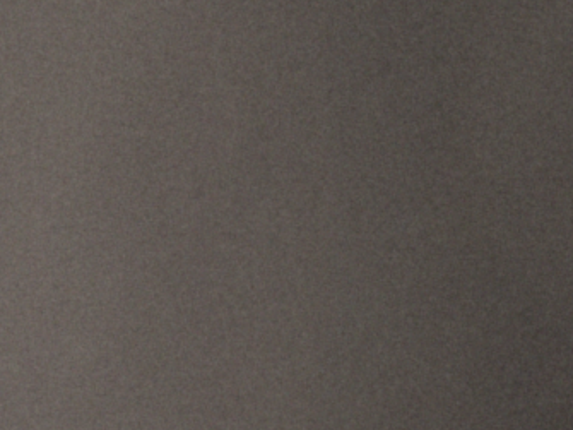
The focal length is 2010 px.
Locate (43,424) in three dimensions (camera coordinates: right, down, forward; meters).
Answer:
(-0.048, 0.041, 0.398)

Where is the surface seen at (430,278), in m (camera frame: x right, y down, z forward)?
(0.019, 0.008, 0.261)

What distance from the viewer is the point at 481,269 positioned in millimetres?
250

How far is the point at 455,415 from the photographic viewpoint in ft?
0.842

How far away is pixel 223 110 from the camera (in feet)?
1.036

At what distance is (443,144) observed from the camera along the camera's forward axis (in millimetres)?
257

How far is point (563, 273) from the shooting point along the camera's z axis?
0.234m

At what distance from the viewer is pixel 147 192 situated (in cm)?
34.4

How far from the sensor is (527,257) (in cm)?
24.1

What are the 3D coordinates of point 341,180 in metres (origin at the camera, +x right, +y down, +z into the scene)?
(0.008, -0.005, 0.282)

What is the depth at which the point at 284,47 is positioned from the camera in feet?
0.970

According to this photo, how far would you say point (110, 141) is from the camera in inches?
14.13
